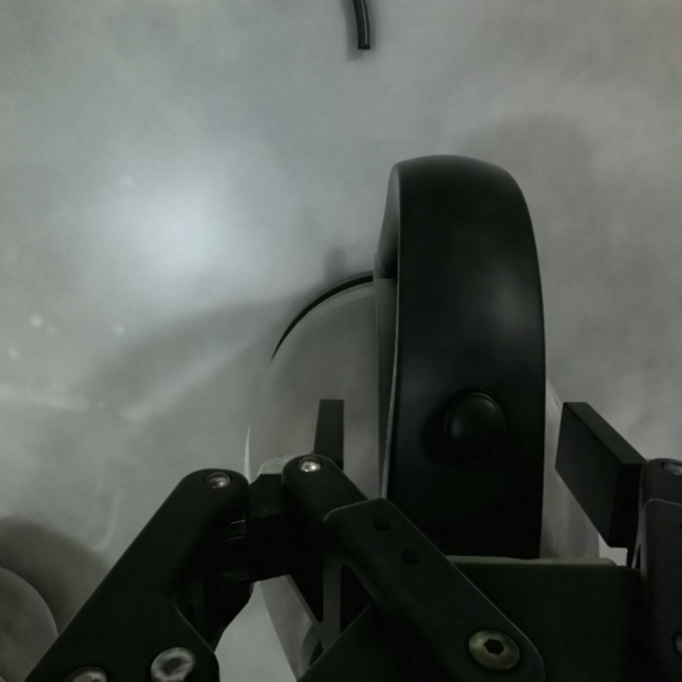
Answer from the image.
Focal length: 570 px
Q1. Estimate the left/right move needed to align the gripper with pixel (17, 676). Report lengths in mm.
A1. 225 mm to the left.

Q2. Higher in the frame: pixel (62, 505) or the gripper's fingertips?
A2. In the frame, the gripper's fingertips appear higher than pixel (62, 505).

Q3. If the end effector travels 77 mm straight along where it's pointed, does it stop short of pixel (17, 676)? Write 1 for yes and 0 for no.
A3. 1

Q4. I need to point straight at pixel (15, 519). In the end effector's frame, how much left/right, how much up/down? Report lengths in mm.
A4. To center pixel (15, 519) on the tool axis, the gripper moves 267 mm to the left and 164 mm down.

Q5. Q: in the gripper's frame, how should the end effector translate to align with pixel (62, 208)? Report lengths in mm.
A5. Approximately 202 mm to the left and 51 mm up.

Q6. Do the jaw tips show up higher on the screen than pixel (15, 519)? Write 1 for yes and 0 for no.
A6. 1.

